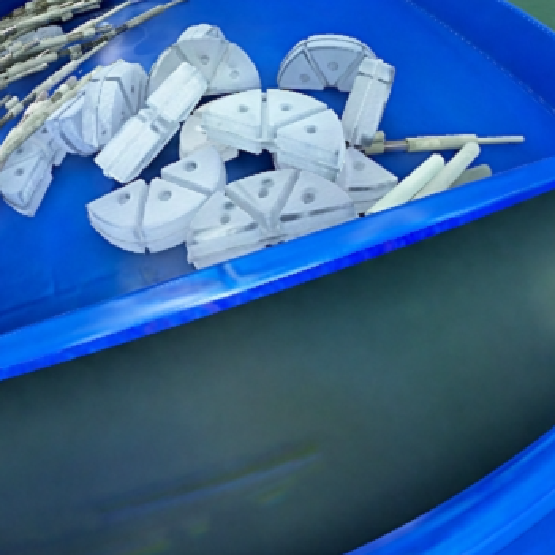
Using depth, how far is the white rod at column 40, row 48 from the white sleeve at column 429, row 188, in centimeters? 18.0
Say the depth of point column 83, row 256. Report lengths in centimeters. 10.7
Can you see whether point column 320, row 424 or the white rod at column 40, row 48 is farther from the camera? white rod at column 40, row 48
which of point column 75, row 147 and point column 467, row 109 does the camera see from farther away point column 467, row 109
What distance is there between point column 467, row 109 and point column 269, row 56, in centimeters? 8.4
